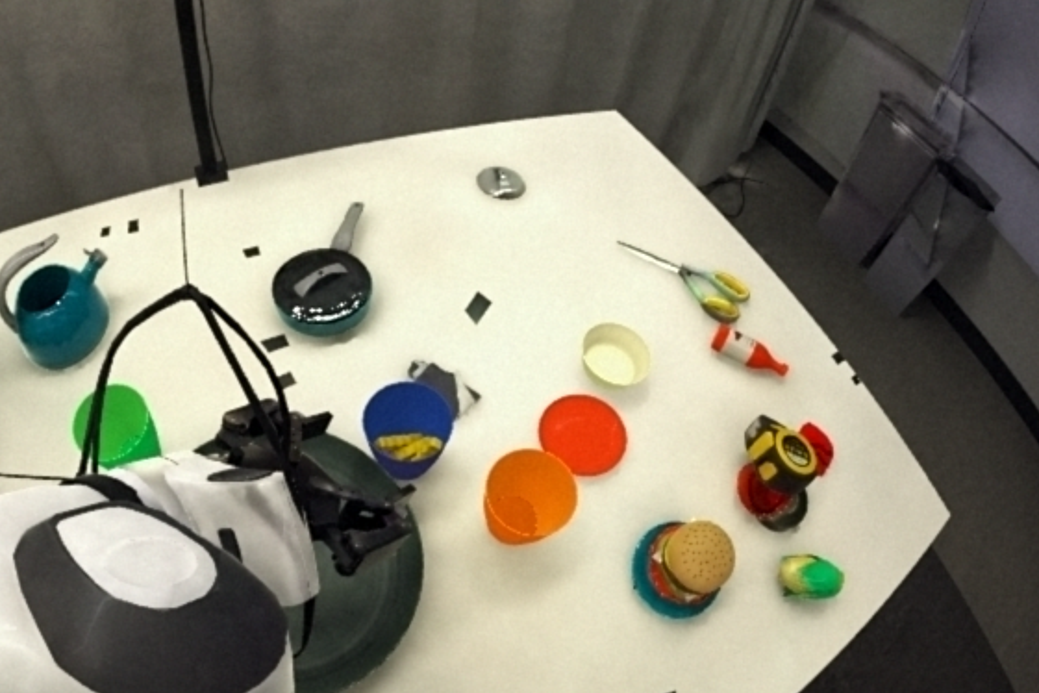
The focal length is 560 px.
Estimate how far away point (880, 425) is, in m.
0.595
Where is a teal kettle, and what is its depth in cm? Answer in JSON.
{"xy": [78, 312], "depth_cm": 52.0}
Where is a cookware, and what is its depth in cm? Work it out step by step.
Position in the image: (326, 277)
Endpoints: (272, 285), (370, 285)
Size in the image = 370 − 272 = 98 px
Real size ≈ 11.1 cm
Depth = focal length × real size / size in the image = 560 × 11.1 / 98 = 63.4 cm
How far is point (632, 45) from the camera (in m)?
1.468
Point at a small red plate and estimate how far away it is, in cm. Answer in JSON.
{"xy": [599, 447], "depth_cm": 54.4}
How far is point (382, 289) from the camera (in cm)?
65.6
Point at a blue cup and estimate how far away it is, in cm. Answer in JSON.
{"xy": [384, 419], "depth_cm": 51.0}
